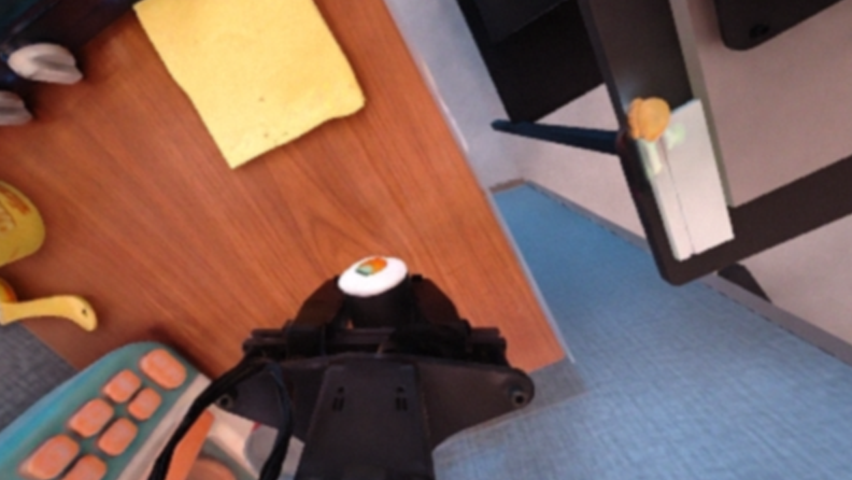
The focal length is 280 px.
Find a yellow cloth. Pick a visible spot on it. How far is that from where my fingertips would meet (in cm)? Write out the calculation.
Where the fingertips would meet: pixel (378, 297), depth ≈ 15.3 cm
Yellow cloth: pixel (221, 38), depth ≈ 16.9 cm
Ahead = object depth − fingertip depth = 16.9 − 15.3 = 1.6 cm
Right of the fingertips ≈ -9.4 cm
Down from the fingertips ≈ -14.8 cm
Total distance = √(ahead² + right² + down²) = √(1.6² + (-9.4)² + (-14.8)²) = 17.6 cm
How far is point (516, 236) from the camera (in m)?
0.650
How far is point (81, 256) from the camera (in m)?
0.227
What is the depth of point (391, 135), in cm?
19.5
